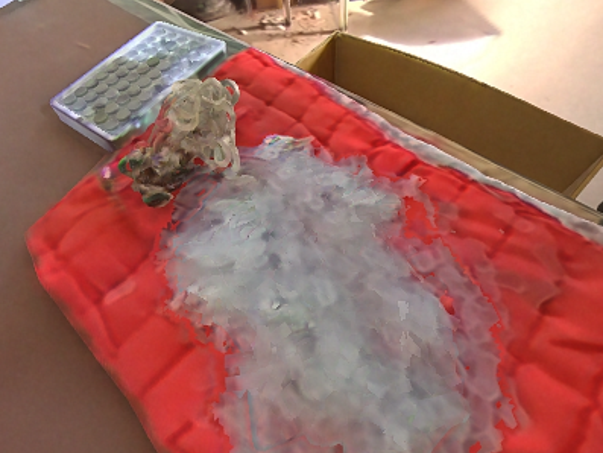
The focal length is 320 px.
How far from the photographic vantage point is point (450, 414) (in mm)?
131

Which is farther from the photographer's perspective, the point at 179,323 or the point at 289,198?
the point at 289,198

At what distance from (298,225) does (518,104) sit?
50.0 centimetres

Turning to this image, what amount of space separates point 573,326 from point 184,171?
211 mm

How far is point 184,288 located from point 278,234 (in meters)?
0.06

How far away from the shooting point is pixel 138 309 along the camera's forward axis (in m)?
0.16

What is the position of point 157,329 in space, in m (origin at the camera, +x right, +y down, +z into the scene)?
(-0.074, 0.052, 0.157)

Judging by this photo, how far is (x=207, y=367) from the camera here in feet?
0.48

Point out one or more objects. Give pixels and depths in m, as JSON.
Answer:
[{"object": "red quilted cloth", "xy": [577, 361], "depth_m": 0.141}]

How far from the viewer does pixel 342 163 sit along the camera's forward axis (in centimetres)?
20.3

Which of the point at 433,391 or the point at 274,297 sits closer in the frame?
the point at 433,391

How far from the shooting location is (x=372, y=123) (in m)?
0.22

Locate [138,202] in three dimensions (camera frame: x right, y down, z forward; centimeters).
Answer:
(-10.7, -1.5, 20.3)

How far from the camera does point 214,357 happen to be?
148 millimetres

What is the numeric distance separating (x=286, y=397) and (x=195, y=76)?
9.43 inches

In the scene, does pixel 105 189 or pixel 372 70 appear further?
pixel 372 70

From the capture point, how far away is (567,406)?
133mm

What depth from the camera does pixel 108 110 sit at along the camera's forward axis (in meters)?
0.24
